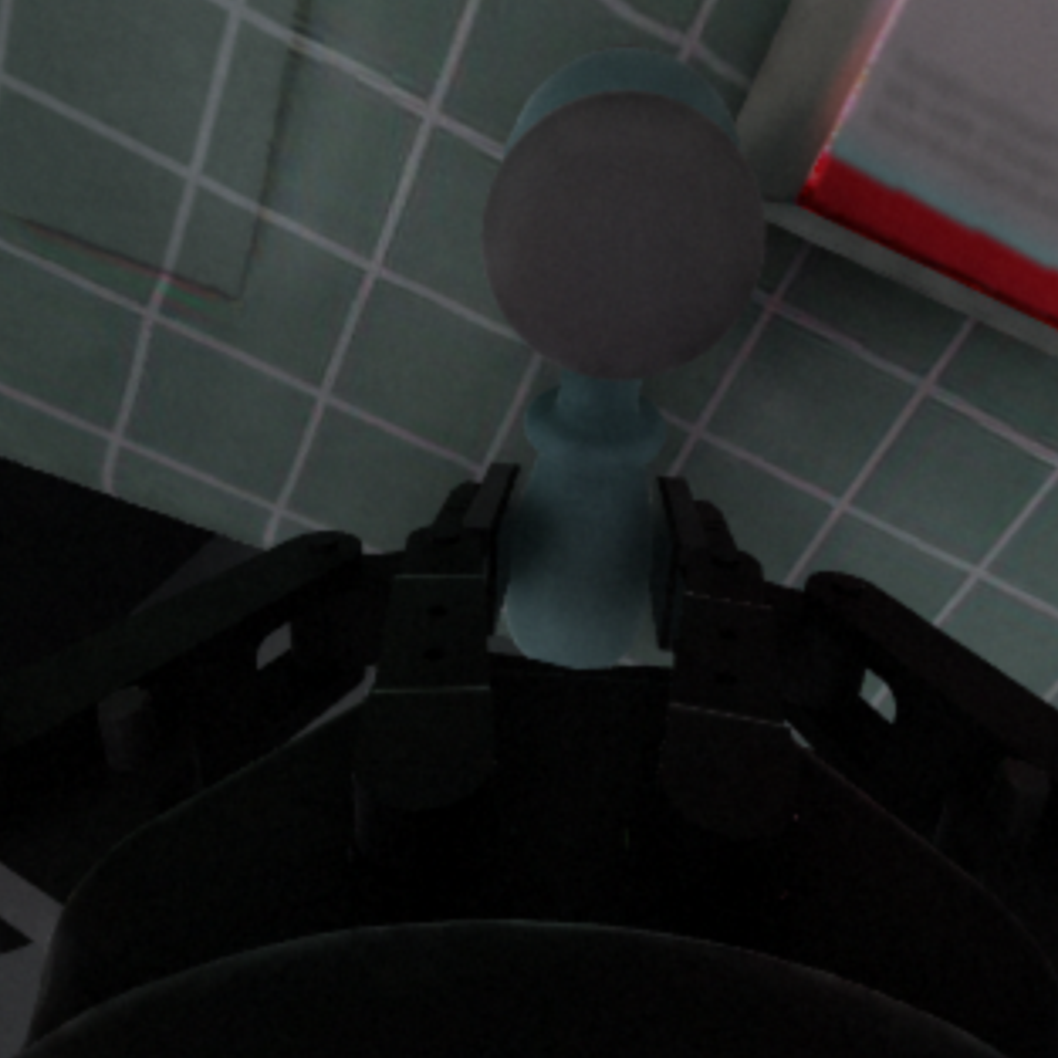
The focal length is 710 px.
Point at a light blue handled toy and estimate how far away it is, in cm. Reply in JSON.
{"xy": [643, 224], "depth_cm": 7.8}
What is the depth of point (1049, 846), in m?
0.077
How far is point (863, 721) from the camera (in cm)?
11.2
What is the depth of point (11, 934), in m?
0.074
